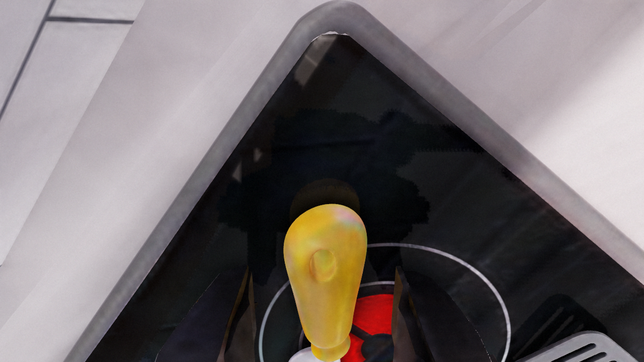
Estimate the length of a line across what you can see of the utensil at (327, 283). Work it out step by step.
Physical span: about 2.0 cm
Edge pixels: (290, 283), (360, 283)
Span in pixels = 360 - 290 = 70 px
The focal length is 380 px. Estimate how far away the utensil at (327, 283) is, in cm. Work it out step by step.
Depth = focal length * physical span / span in pixels = 380 * 2.0 / 70 = 10.9 cm
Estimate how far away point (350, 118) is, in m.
0.109
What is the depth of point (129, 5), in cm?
9.6
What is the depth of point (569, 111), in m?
0.112
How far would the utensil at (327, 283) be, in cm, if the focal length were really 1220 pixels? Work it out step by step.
Depth = focal length * physical span / span in pixels = 1220 * 2.0 / 70 = 34.9 cm
